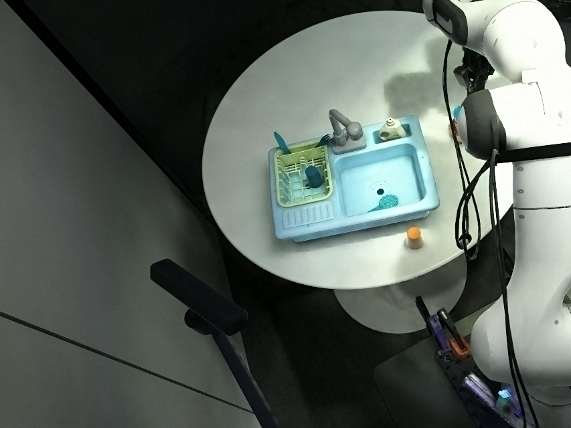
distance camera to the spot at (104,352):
1.26 m.
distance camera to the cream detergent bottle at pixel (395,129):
1.25 m.
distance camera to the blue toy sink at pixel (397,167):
1.31 m.
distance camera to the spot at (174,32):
1.94 m.
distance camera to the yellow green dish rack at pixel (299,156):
1.35 m.
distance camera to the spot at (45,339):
1.07 m.
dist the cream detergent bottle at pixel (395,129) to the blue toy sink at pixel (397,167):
0.10 m.
